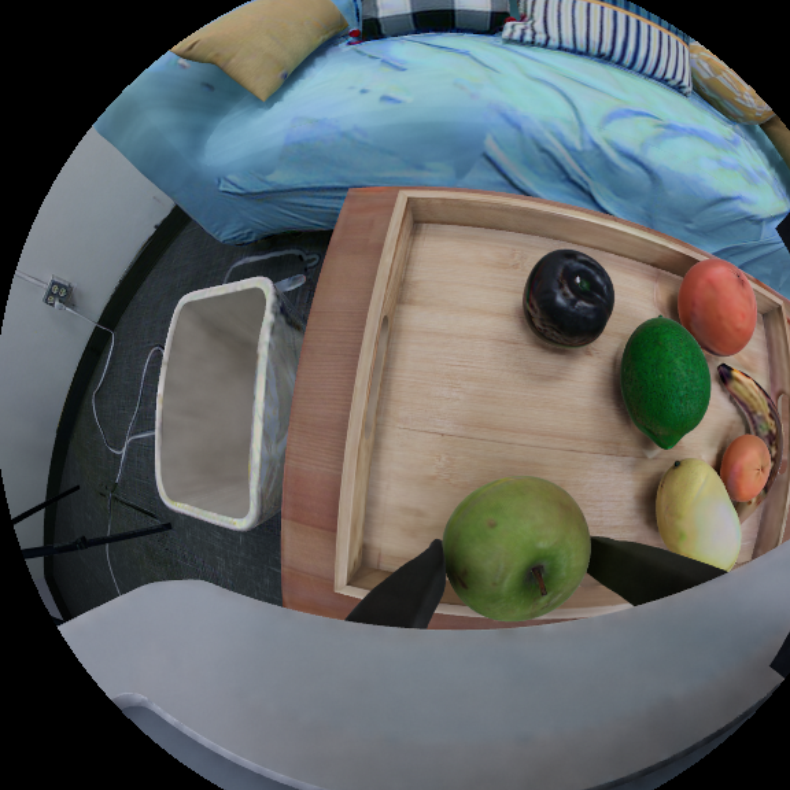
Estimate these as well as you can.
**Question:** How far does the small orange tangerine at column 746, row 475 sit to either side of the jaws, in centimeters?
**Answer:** right by 20.7

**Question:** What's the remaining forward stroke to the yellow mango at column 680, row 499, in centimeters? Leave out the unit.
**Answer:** 1.0

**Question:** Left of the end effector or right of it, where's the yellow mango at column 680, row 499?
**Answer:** right

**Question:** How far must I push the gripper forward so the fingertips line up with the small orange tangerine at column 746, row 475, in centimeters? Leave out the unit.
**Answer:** 1.7

